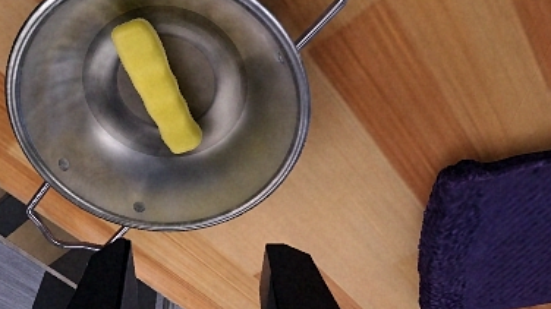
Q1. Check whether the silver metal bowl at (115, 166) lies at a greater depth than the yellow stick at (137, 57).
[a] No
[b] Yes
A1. [b]

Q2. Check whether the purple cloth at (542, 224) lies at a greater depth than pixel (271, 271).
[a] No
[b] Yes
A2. [b]

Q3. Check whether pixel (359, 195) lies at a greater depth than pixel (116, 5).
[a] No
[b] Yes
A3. [b]

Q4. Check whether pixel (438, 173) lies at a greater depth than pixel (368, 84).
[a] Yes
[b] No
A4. [a]

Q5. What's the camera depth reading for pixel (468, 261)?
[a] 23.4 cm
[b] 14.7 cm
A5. [a]

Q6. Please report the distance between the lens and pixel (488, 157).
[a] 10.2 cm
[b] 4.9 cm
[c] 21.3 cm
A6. [c]

